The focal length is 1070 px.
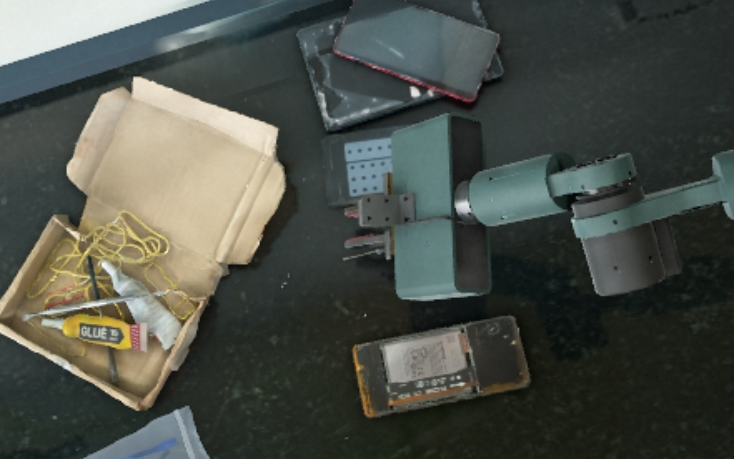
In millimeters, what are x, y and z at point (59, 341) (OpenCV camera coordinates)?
(-303, 111, 1062)

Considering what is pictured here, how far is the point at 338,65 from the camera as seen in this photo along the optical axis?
3.595 feet

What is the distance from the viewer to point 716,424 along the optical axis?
99.0 centimetres

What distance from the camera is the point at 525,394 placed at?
3.323 ft

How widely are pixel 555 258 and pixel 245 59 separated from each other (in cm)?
37.9

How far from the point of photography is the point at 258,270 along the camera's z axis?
3.494 ft

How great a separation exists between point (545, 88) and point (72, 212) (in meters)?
0.49

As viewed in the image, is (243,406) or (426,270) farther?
(243,406)

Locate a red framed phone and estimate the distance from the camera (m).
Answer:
[450, 59], 1.078 m

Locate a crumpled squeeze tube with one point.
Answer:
(163, 325)

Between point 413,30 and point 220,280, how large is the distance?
1.043 ft

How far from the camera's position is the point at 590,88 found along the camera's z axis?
1.07 m

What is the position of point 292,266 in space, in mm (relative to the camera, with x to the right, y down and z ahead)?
(-74, 37, 1062)

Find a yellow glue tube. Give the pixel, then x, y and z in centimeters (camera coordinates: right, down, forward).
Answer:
(89, 326), at (-26.9, 9.4, 104.3)

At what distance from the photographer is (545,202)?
82.5 cm

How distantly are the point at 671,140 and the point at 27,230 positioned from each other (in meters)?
0.65

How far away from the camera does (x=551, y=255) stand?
40.97 inches

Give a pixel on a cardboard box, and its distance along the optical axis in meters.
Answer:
(210, 193), 1.064 meters

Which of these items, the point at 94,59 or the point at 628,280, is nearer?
the point at 628,280

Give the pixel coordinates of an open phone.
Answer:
[498, 341]

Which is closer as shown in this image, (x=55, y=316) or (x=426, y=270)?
(x=426, y=270)

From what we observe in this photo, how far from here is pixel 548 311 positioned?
1.03m
